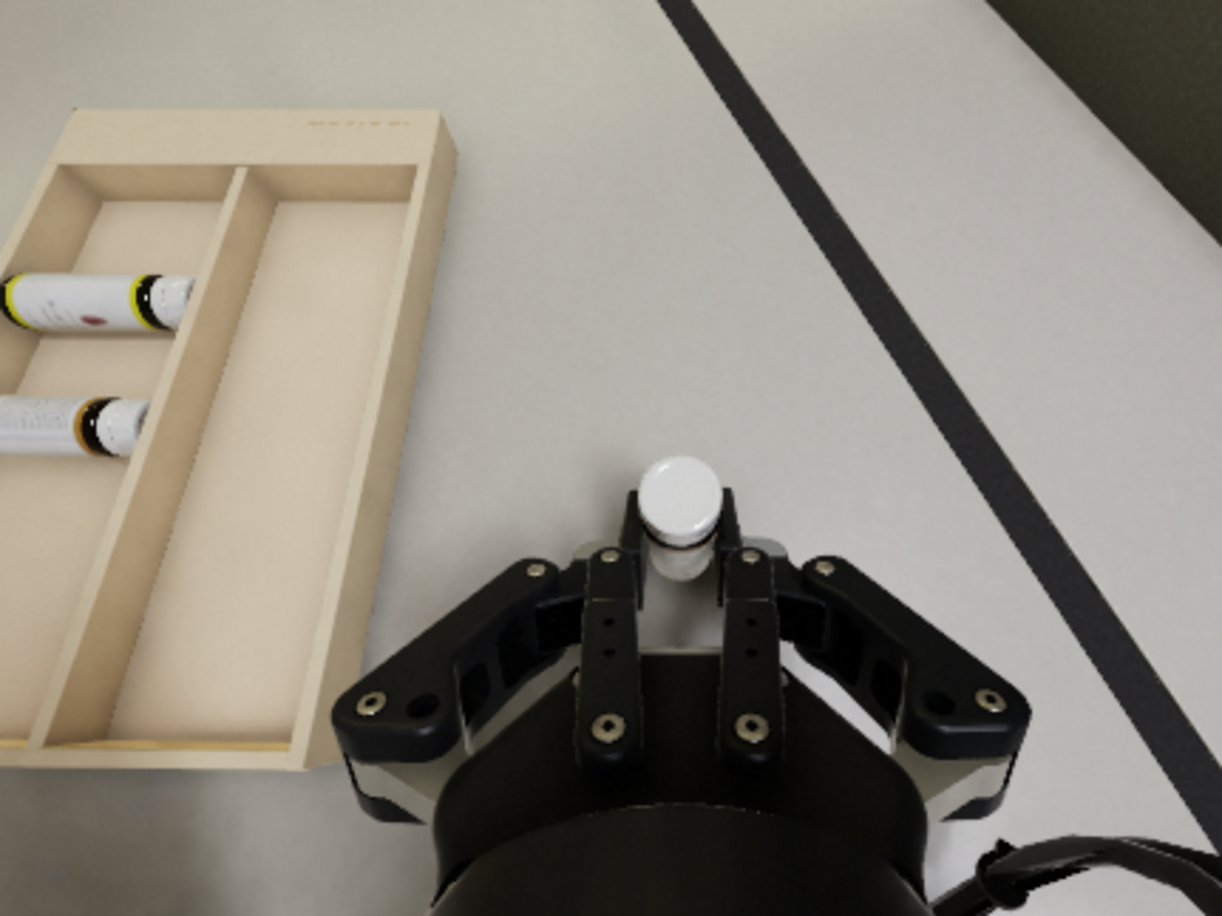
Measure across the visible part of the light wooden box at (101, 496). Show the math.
Actual size ≈ 27.7 cm
Edges: (50, 768), (175, 110)
Size in pixels = √((175 − 50)² + (768 − 110)²) = 670 px
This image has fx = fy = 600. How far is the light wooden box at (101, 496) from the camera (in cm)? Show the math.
Distance = focal length × actual size / size in pixels = 600 × 27.7 / 670 = 24.8 cm
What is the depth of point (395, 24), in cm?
34.7
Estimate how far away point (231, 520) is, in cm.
23.7
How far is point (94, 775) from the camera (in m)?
0.208
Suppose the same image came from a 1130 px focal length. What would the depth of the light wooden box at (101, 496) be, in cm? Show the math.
Distance = focal length × actual size / size in pixels = 1130 × 27.7 / 670 = 46.7 cm
